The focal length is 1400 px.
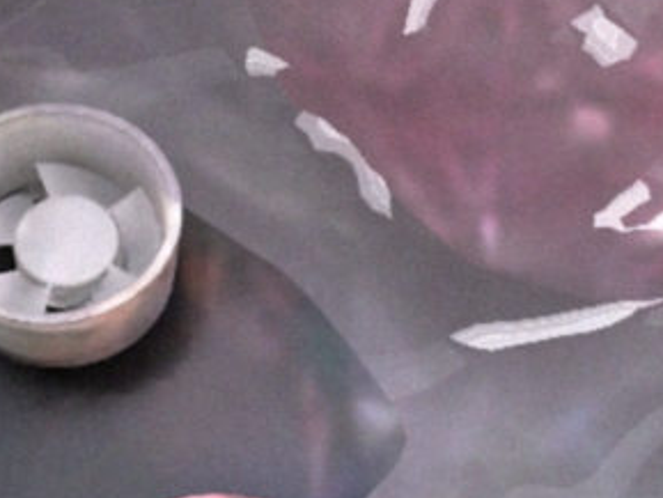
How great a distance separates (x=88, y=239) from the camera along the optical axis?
0.30m

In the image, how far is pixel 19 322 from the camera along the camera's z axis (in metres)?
0.28

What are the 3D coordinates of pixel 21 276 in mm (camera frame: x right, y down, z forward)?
(-69, 6, 305)

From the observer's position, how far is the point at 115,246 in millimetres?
305

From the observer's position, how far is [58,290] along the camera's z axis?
29.9 cm

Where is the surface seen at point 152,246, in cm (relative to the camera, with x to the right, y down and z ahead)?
(-4.0, -0.1, 31.1)

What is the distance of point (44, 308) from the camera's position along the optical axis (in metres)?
0.29

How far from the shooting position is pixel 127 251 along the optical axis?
0.31 m

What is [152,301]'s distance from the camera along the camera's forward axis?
296mm

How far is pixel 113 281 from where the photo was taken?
0.990 ft

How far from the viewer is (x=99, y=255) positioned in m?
0.30
